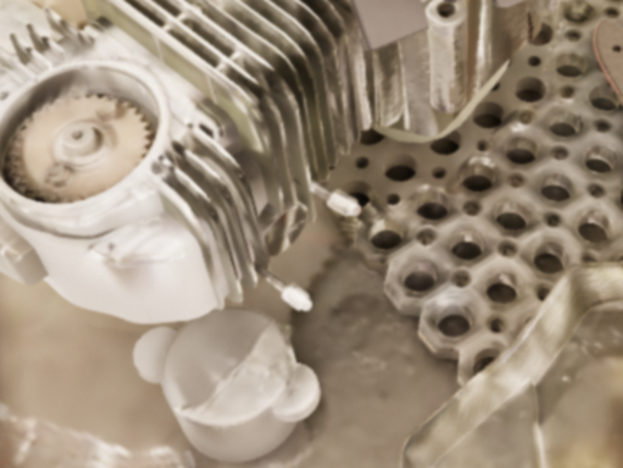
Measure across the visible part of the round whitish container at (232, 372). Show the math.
Actual size ≈ 7.6 cm
Edges: (175, 416), (286, 333)
Apparent size = √((286 - 175)² + (416 - 333)²) = 139 px
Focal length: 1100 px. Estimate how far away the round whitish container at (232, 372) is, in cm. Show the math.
Depth = focal length · actual size / apparent size = 1100 · 7.6 / 139 = 60.1 cm
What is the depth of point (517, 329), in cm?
68.2
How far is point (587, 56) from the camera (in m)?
0.81
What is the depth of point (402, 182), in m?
0.74
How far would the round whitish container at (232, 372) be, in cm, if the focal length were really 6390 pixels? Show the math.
Depth = focal length · actual size / apparent size = 6390 · 7.6 / 139 = 349.4 cm
